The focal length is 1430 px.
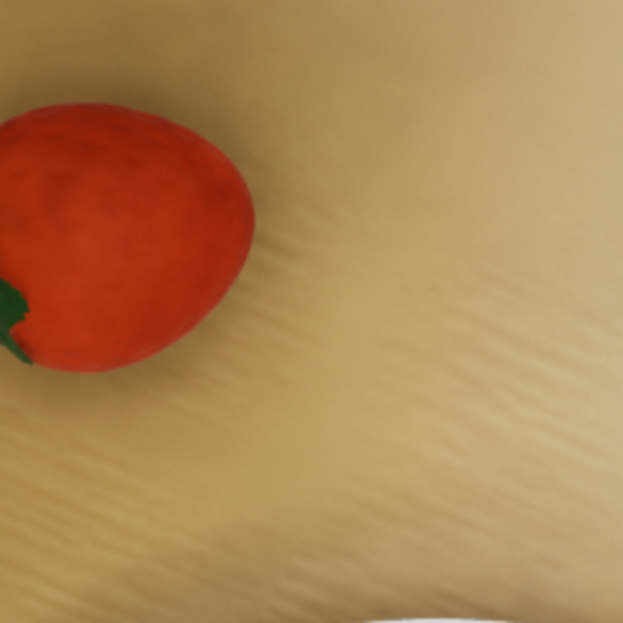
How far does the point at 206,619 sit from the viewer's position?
26.8 centimetres

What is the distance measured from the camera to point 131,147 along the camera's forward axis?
0.22 m

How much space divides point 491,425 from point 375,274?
35mm

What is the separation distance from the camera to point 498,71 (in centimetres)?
25.8

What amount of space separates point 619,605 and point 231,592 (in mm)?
72

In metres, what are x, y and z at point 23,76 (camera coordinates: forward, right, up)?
(0.254, -0.052, 0.042)

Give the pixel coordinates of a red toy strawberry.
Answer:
[147, 229]

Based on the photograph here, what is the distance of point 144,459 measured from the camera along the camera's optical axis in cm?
26.4

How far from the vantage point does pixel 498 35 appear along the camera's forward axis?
10.13 inches

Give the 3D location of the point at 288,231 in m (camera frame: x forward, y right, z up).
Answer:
(0.260, -0.004, 0.015)

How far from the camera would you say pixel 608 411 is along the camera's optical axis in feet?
0.88

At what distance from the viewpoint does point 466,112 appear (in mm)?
259

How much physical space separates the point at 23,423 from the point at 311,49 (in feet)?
0.28

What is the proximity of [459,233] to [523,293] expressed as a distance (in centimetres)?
1.6

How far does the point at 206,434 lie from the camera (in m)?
0.26
